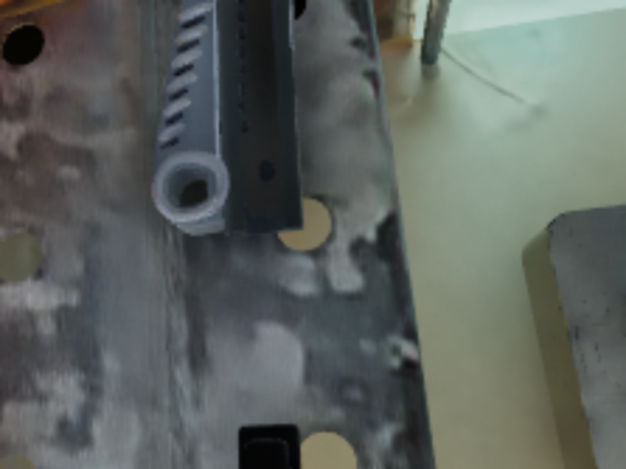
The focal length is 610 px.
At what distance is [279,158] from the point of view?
5.11 inches

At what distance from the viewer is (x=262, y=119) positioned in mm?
132

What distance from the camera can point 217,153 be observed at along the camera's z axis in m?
0.130

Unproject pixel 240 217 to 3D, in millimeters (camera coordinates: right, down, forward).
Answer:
(-16, -4, 127)

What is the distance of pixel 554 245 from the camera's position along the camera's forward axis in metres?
1.087

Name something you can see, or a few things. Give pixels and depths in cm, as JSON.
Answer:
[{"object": "dark grey knife blade", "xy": [259, 23], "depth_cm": 13.8}, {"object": "grey utility knife handle", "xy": [206, 15], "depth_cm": 13.9}]

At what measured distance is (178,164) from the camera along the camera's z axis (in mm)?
131

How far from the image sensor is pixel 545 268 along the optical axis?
1.119 m

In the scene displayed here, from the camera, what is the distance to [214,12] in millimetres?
138

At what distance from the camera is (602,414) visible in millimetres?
1023
